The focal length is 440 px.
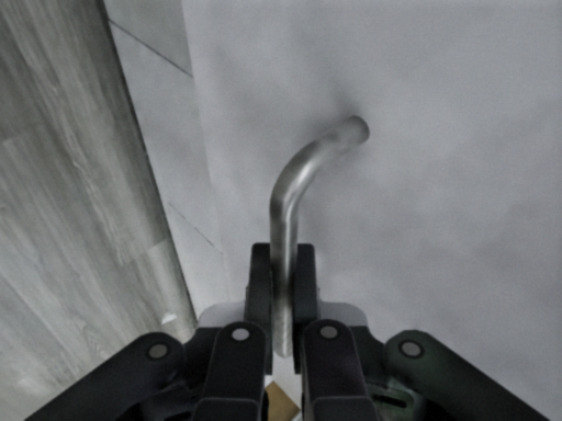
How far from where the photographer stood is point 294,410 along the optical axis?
34.0cm

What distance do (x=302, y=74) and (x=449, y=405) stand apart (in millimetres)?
87

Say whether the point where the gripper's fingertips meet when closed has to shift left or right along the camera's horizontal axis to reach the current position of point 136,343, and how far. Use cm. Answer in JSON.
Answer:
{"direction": "left", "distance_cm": 3.4}

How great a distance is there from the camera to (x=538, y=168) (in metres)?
0.084

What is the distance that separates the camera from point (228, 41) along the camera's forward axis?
0.138 meters

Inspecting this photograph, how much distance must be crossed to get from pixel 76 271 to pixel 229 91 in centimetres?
109.0

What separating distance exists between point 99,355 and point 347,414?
1.475 m

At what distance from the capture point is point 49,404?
3.46 inches

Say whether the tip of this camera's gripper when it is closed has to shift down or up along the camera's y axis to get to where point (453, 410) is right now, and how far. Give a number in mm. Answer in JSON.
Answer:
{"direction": "down", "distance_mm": 21}

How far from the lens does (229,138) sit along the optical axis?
6.79 inches

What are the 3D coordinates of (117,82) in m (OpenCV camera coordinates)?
(-0.330, -0.259, 0.894)

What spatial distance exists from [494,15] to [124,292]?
1333 millimetres

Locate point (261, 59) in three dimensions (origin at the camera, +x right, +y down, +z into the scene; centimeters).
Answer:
(-0.6, -4.5, 13.1)

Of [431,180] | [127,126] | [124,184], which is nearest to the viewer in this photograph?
[431,180]

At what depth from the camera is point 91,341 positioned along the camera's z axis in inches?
51.46

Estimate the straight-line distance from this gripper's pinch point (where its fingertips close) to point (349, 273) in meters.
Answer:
0.025

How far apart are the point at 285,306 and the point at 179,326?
1.570m

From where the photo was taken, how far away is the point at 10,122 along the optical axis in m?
0.791

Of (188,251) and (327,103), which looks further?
(188,251)

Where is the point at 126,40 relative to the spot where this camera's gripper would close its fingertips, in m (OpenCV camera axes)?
(-0.238, -0.282, 0.531)

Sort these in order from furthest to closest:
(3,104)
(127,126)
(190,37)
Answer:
(127,126)
(3,104)
(190,37)

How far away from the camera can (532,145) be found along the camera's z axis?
0.082 meters

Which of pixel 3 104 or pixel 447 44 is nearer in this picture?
pixel 447 44

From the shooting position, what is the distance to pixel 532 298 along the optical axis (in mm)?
102

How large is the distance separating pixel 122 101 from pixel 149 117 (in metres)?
0.183

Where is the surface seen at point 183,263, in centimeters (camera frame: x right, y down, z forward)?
(-25.7, 14.1, 117.1)
